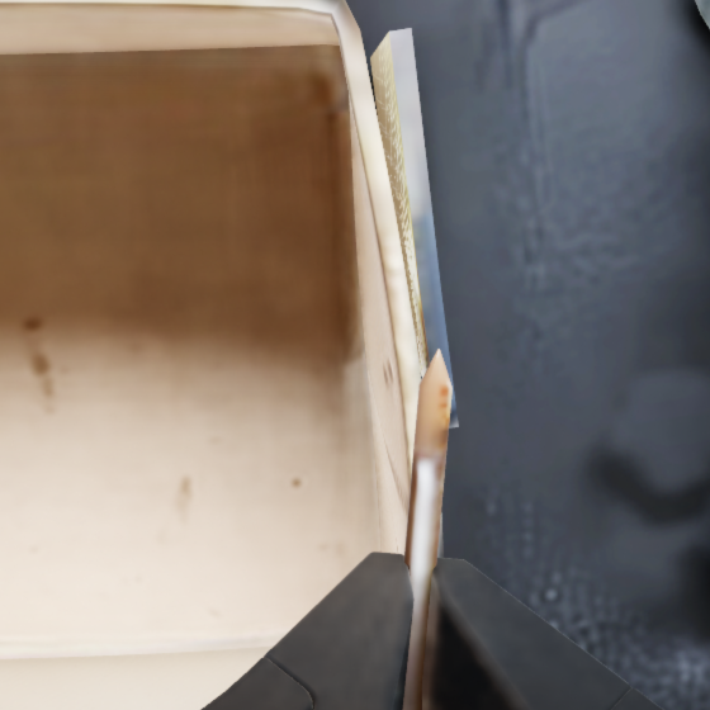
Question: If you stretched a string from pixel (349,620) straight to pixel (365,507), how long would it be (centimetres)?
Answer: Somewhere around 12.0 centimeters.

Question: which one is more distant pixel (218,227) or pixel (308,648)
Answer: Farther: pixel (218,227)

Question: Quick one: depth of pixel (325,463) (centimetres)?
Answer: The camera is 19.9 centimeters from pixel (325,463).

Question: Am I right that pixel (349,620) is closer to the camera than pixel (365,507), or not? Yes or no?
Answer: Yes.

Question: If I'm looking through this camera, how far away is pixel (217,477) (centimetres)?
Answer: Looks like 20.0 centimeters.

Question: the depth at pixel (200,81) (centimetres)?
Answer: The depth is 17.9 centimeters.

